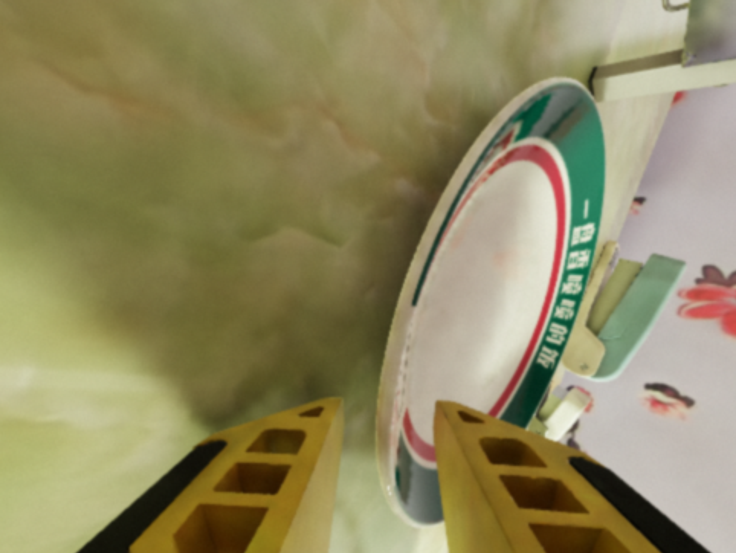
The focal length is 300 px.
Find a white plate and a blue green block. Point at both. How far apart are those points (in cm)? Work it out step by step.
White plate: at (522, 271), depth ≈ 17.4 cm
Blue green block: at (628, 323), depth ≈ 30.6 cm
Difference in the image plane ≈ 18.1 cm
Depth difference = 30.6 - 17.4 = 13.2 cm
Straight-line distance = √(difference in the image plane² + depth difference²) = √(18.1² + 13.2²) = 22.4 cm
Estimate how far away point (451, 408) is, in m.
0.08
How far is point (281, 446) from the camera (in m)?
0.07
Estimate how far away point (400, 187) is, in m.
0.10
